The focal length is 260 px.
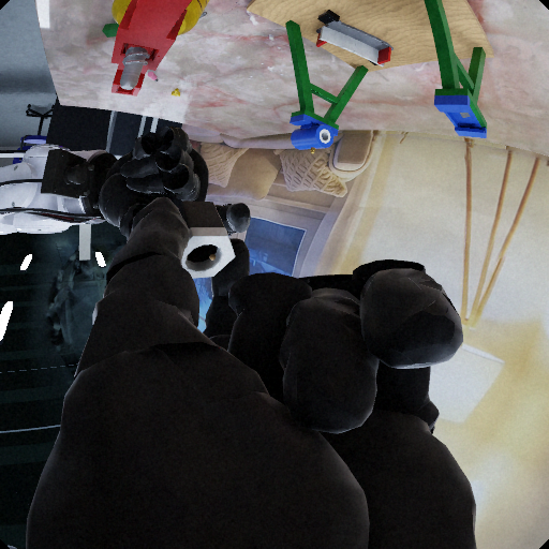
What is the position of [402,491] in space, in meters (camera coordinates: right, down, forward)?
(0.019, 0.032, 0.026)

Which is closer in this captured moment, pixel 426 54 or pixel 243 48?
pixel 426 54

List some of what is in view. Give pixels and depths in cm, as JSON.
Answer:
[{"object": "bearing", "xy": [324, 136], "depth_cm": 25.8}]

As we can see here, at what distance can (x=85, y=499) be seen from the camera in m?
0.015

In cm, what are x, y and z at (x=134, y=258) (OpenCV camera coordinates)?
(-5.0, -0.6, 8.6)

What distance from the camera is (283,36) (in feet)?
0.790

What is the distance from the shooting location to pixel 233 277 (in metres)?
0.121

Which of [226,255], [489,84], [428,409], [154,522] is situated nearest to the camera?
[154,522]

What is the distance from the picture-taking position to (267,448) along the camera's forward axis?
2.7 cm

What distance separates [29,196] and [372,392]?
1.050ft

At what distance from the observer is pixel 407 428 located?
0.164 feet

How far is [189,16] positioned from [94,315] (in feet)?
0.500

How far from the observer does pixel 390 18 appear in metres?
0.148

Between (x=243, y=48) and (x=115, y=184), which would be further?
(x=243, y=48)

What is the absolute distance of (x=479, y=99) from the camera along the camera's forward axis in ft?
0.754

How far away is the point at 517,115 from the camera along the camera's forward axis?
210mm

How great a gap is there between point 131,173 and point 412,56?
1.061 feet

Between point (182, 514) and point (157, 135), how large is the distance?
0.222 metres
